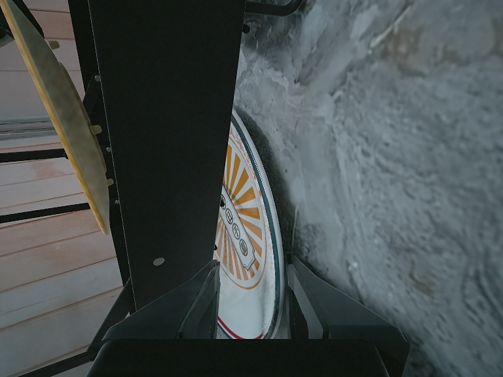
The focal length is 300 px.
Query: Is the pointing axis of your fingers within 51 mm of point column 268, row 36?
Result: no
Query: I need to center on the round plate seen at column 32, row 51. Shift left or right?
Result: left
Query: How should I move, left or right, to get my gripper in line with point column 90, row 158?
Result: left
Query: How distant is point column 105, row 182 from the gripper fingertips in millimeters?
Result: 127 mm
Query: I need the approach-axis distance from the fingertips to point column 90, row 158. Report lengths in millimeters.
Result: 47 mm
